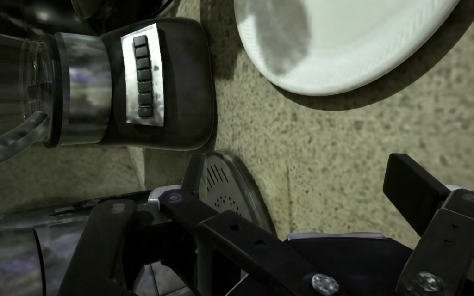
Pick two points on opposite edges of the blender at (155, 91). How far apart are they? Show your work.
True size: about 15.7 cm
Endpoints: (152, 148), (160, 17)
Size in pixels = sqrt((160 - 152)^2 + (148 - 17)^2) = 131 px
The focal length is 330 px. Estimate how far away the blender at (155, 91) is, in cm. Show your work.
Distance = focal length * true size / size in pixels = 330 * 15.7 / 131 = 39.5 cm
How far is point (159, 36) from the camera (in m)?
0.376
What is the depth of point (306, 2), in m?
0.293
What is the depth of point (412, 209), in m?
0.138
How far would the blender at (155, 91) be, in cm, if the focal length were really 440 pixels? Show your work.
Distance = focal length * true size / size in pixels = 440 * 15.7 / 131 = 52.7 cm
